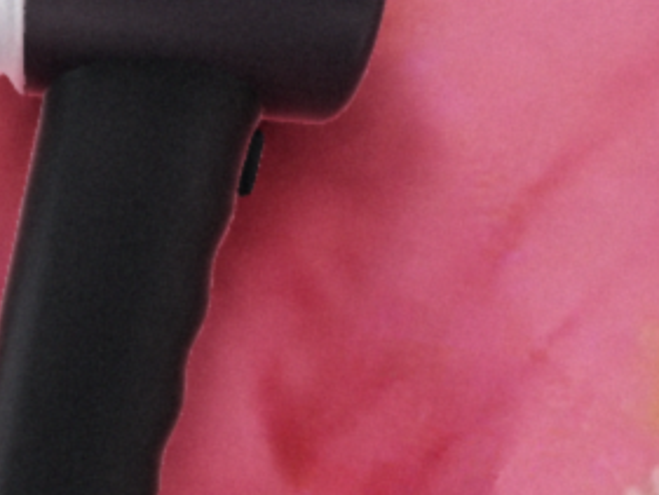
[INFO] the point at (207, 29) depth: 17.6 cm
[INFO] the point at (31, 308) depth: 17.5 cm
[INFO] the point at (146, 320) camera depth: 17.9 cm
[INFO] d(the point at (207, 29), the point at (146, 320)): 5.4 cm
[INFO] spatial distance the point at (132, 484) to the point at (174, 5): 8.9 cm
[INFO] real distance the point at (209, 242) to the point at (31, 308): 3.7 cm
